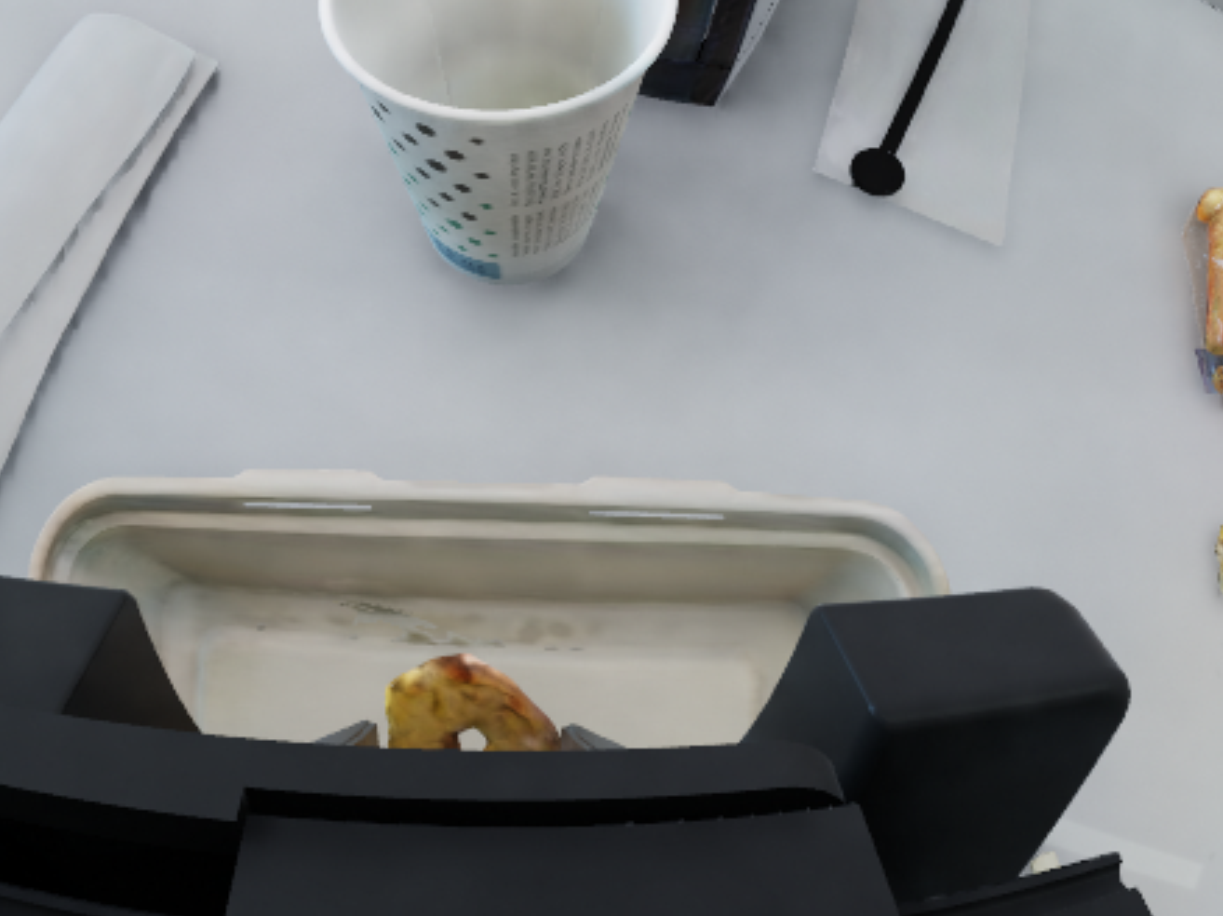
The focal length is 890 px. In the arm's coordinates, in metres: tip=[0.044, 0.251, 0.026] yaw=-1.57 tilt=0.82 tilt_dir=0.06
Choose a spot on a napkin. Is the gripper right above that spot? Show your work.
Napkin: at (900, 26)
Going straight down, the gripper lands at: (490, 723)
Error right in the picture ≈ 0.172 m
Error up in the picture ≈ 0.269 m
Picture right, in the arm's axes = (cos(yaw), sin(yaw)) = (cos(-1.57), sin(-1.57)) = (0.001, -1.000)
Picture up, in the arm's axes = (-sin(yaw), cos(yaw)) = (1.000, 0.001)
Move = error right × picture right + error up × picture up = 0.172 × (0.001, -1.000) + 0.269 × (1.000, 0.001) = (0.269, -0.172) m
New position = tip + move = (0.044, 0.251) + (0.269, -0.172) = (0.313, 0.079) m
Length of the move = √(0.269² + (-0.172)²) = 0.319 m
Lined up (within 0.02 m)? 0.319 ≥ 0.02, so no
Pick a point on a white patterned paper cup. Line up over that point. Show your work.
White patterned paper cup: at (523, 57)
Going straight down, the gripper lands at: (490, 723)
Error right in the picture ≈ 0.009 m
Error up in the picture ≈ 0.206 m
Picture right, in the arm's axes = (cos(yaw), sin(yaw)) = (cos(-1.57), sin(-1.57)) = (0.001, -1.000)
Picture up, in the arm's axes = (-sin(yaw), cos(yaw)) = (1.000, 0.001)
Move = error right × picture right + error up × picture up = 0.009 × (0.001, -1.000) + 0.206 × (1.000, 0.001) = (0.206, -0.009) m
New position = tip + move = (0.044, 0.251) + (0.206, -0.009) = (0.250, 0.242) m
Length of the move = √(0.206² + (-0.009)²) = 0.206 m
Lined up already (within 0.02 m)? 0.206 ≥ 0.02, so no
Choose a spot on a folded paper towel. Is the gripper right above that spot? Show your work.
Folded paper towel: at (48, 174)
Going straight down, the gripper lands at: (490, 723)
Error right in the picture ≈ -0.171 m
Error up in the picture ≈ 0.183 m
Picture right, in the arm's axes = (cos(yaw), sin(yaw)) = (cos(-1.57), sin(-1.57)) = (0.001, -1.000)
Picture up, in the arm's axes = (-sin(yaw), cos(yaw)) = (1.000, 0.001)
Move = error right × picture right + error up × picture up = -0.171 × (0.001, -1.000) + 0.183 × (1.000, 0.001) = (0.183, 0.171) m
New position = tip + move = (0.044, 0.251) + (0.183, 0.171) = (0.227, 0.422) m
Length of the move = √(0.183² + 0.171²) = 0.250 m
Lined up (within 0.02 m)? 0.250 ≥ 0.02, so no
